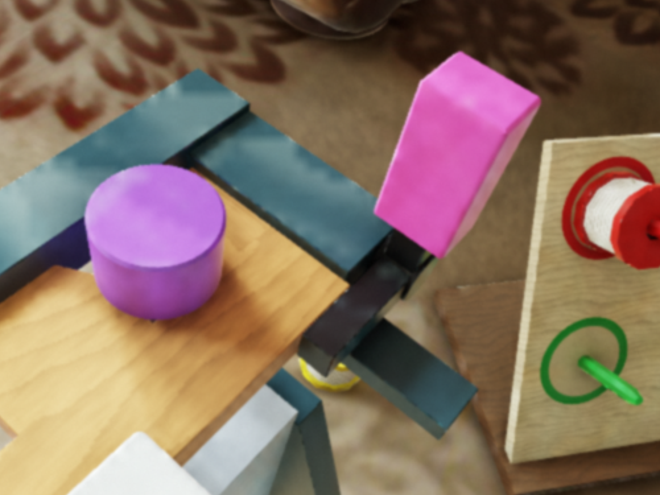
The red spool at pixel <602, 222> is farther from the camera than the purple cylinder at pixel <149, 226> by twenty-eight centimetres.
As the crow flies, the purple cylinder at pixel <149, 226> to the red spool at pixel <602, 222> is thirty-three centimetres.
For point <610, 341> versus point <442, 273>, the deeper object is point <442, 273>.
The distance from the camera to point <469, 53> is seventy-six centimetres.
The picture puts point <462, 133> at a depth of eleven centimetres.
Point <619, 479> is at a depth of forty-eight centimetres.
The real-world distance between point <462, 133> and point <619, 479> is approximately forty-four centimetres.
